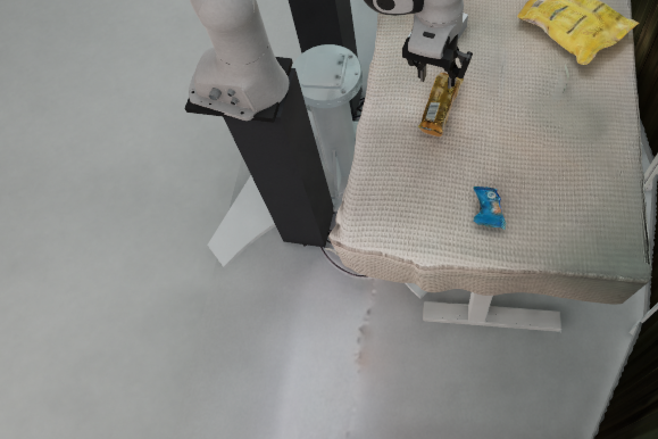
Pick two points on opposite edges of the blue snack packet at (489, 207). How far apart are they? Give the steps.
Actual size ≈ 7.7 cm
Edge pixels: (489, 187), (489, 227)
Size in the image = 227 - 187 = 40 px
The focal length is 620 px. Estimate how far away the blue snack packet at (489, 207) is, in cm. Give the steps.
Distance = focal length * actual size / size in the image = 620 * 7.7 / 40 = 119.3 cm
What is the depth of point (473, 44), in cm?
144.5
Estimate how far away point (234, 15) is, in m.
1.042
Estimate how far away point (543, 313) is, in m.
1.836
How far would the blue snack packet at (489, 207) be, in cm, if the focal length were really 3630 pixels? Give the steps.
Distance = focal length * actual size / size in the image = 3630 * 7.7 / 40 = 698.8 cm
